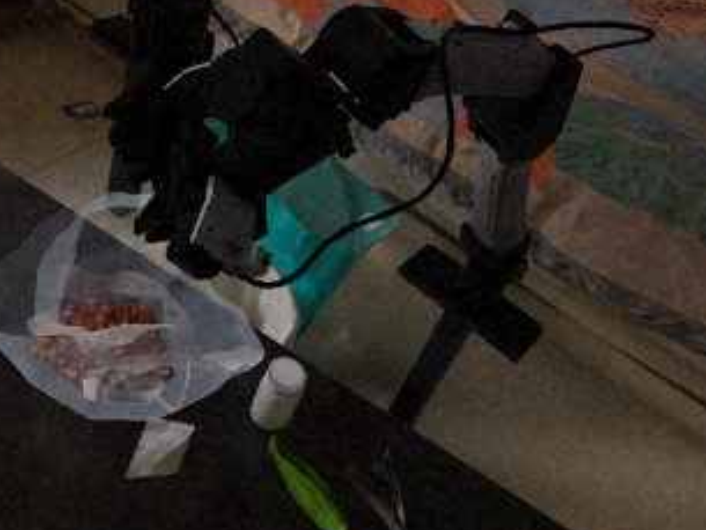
Q: In three-dimensional space, how far apart are the point at (184, 61) and the point at (508, 346) in millimetres?
A: Somewhere around 564 millimeters.
Q: Let me know the depth of the point at (413, 77). (in millimetres)
A: It's 626 millimeters away.
Q: How far are the point at (295, 255) and the point at (371, 484) from each other in millimetres?
A: They're about 547 millimeters apart.
